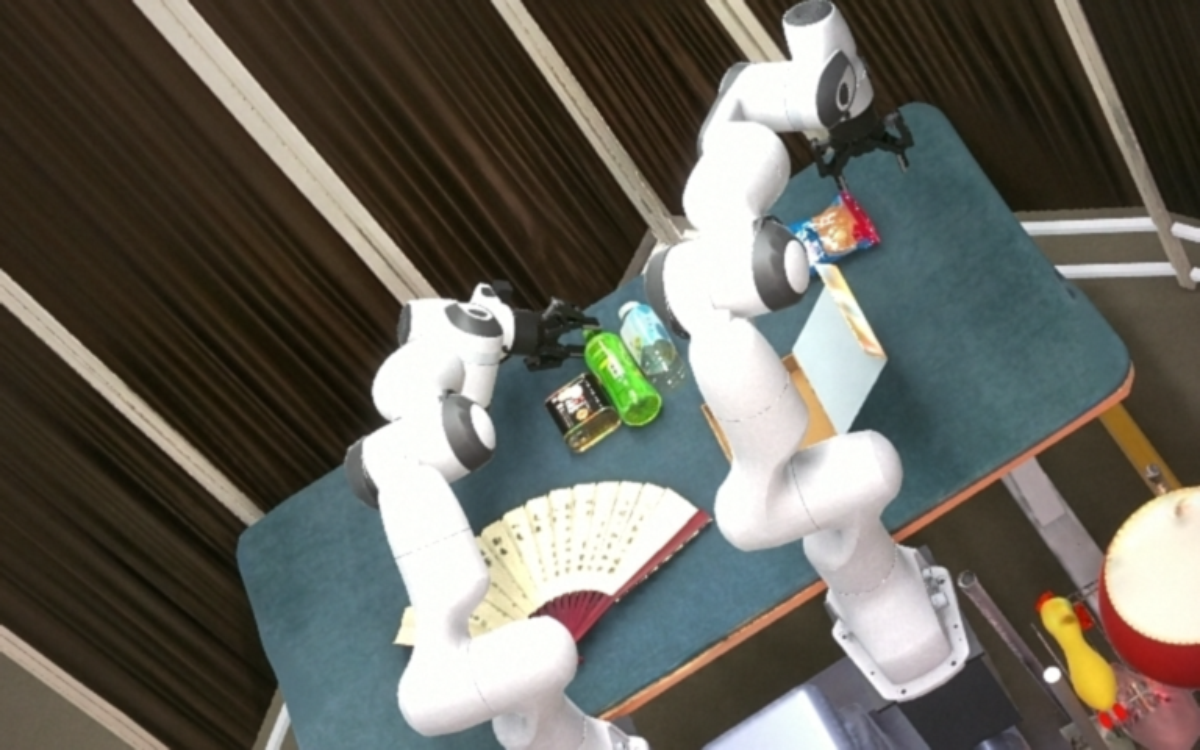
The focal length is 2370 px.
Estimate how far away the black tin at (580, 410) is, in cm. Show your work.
Physical span ≈ 10.3 cm
Opposite edges: (564, 386), (600, 439)
Span in pixels = sqrt((600 - 564)^2 + (439 - 386)^2) = 64 px
Depth = focal length * physical span / span in pixels = 2370 * 10.3 / 64 = 381.4 cm
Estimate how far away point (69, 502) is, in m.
3.970
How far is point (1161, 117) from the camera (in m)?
3.892
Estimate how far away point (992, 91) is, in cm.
398.2
